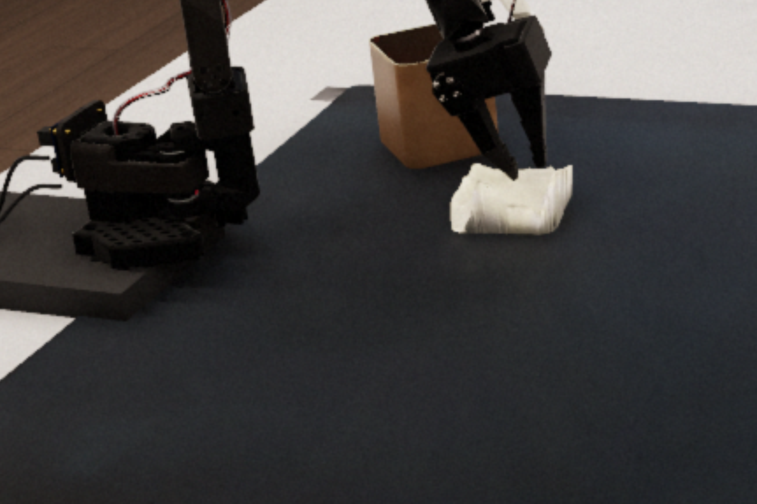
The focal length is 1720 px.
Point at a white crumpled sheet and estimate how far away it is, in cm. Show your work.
Position in the image: (494, 199)
Edge pixels: (453, 198), (569, 200)
Size in pixels = √((569 − 453)² + (200 − 198)²) = 116 px
Actual size ≈ 7.8 cm
Distance = focal length × actual size / size in pixels = 1720 × 7.8 / 116 = 115.7 cm
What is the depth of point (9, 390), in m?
1.00
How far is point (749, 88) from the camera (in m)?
1.34
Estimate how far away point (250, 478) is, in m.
0.89
